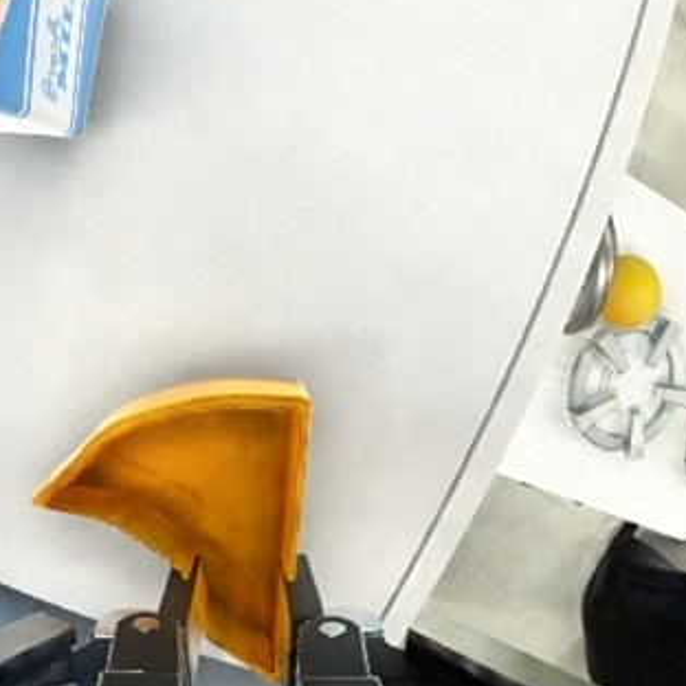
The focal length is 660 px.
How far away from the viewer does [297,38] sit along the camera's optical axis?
142 millimetres

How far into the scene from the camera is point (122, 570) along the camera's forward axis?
164 millimetres

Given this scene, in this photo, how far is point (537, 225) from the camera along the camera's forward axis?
0.526ft

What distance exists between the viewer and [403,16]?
0.145m

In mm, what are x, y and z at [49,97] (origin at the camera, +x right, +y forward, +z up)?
(-53, 107, 46)

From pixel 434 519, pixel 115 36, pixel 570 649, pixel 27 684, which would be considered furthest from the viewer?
pixel 570 649

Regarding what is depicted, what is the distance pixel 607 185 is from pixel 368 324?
72mm

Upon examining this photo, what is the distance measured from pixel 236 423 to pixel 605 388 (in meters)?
0.530

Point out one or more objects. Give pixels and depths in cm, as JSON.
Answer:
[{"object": "orange wedge shaped scoop", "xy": [194, 462], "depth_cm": 14.0}]

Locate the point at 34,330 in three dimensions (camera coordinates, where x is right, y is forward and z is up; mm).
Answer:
(-74, 147, 3)

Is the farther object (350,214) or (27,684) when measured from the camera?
(350,214)

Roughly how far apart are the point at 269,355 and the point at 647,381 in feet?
1.782

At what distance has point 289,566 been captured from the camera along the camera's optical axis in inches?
5.24

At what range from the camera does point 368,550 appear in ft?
0.566

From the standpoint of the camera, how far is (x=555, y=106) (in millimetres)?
155

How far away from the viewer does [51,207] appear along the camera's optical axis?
0.464 ft

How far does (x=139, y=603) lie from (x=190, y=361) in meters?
0.072
